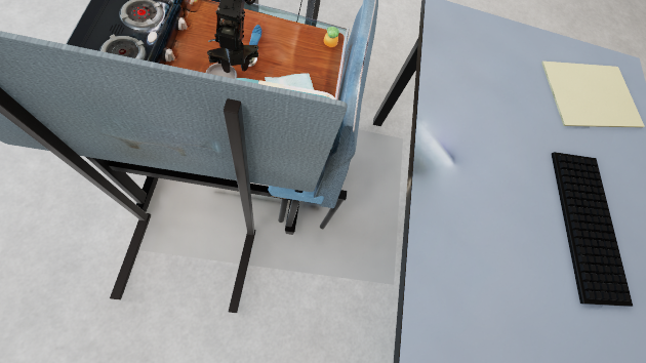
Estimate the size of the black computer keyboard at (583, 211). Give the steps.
Physical size ≈ 35.5 cm
Opposite edges: (569, 154), (606, 305)
Apparent size = sqrt((606 - 569)^2 + (305 - 154)^2) = 155 px
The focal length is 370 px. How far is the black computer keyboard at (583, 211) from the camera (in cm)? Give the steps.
Distance = focal length * physical size / apparent size = 370 * 35.5 / 155 = 84.7 cm
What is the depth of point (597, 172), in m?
0.955
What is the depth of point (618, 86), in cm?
112.4
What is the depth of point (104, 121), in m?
0.659
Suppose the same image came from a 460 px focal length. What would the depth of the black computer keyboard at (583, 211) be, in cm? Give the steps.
Distance = focal length * physical size / apparent size = 460 * 35.5 / 155 = 105.4 cm
